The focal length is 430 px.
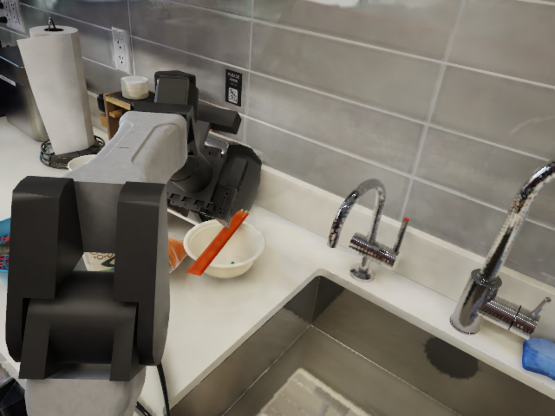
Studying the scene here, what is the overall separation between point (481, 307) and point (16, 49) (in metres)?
1.362

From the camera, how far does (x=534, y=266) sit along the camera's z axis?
0.725 meters

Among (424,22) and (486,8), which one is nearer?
(486,8)

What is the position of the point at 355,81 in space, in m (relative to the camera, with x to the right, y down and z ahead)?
(0.143, -0.232, 0.791)

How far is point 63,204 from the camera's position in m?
0.274

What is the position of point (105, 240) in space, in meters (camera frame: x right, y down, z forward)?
(-0.123, 0.023, 0.310)

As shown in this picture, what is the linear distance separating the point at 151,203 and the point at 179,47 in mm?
861

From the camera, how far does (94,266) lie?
0.758 m

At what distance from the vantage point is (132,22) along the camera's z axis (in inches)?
43.21

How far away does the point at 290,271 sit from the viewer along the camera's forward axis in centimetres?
85.2

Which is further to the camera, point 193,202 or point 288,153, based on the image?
point 288,153

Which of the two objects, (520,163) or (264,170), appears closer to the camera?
(520,163)

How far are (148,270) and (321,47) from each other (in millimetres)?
654

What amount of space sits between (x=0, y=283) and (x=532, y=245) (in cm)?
90.8

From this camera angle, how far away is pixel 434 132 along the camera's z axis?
0.740 m

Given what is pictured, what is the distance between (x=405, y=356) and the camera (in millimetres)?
833

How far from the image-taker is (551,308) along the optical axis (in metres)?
0.716

